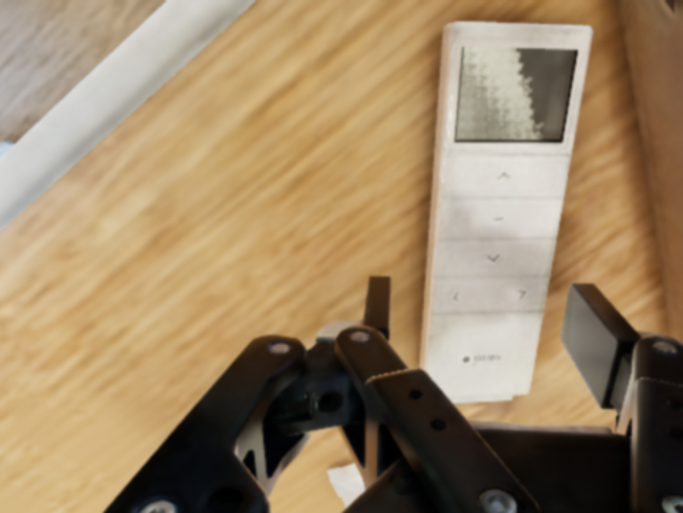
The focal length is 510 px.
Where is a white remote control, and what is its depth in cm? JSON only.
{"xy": [508, 258], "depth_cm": 17.4}
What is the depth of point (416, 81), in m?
0.16
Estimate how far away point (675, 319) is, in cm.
20.3
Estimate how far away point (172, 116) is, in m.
0.16
